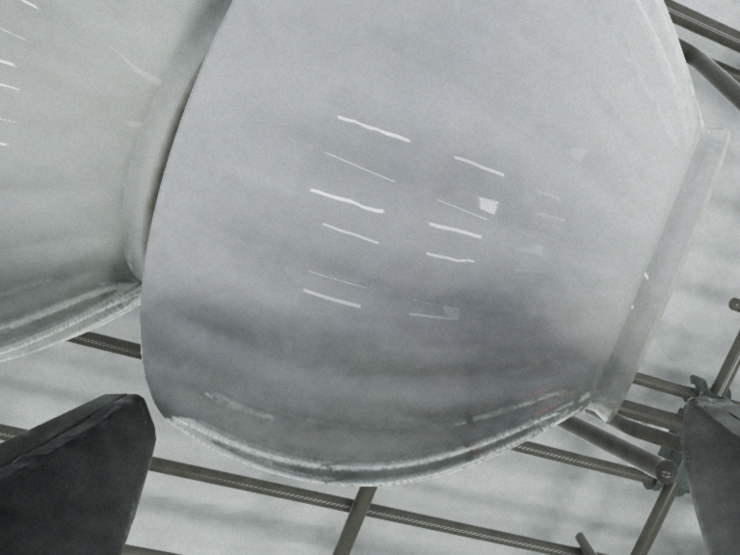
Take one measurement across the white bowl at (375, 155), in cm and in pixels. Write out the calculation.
Actual span ~ 7.3 cm
Opposite edges: (195, 80), (680, 274)
Span in the image = sqrt((680 - 195)**2 + (274 - 80)**2) = 522 px
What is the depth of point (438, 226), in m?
0.110
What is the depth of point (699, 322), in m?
0.290
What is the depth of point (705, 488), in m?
0.134
